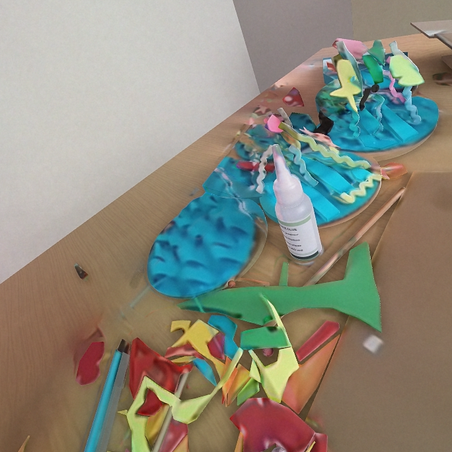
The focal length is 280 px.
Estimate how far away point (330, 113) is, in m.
0.455
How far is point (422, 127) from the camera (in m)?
0.341
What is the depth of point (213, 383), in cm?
22.5
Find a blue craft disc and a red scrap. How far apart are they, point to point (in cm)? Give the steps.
Blue craft disc: pixel (203, 265), depth: about 31.3 cm
Red scrap: pixel (89, 369), depth: about 28.2 cm
Gap in the image plane: about 15.2 cm
Depth gap = 31.3 - 28.2 = 3.1 cm
Distance = sqrt(gap in the image plane^2 + depth gap^2) = sqrt(15.2^2 + 3.1^2) = 15.5 cm
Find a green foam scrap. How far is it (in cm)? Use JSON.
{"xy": [363, 298], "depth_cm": 22.2}
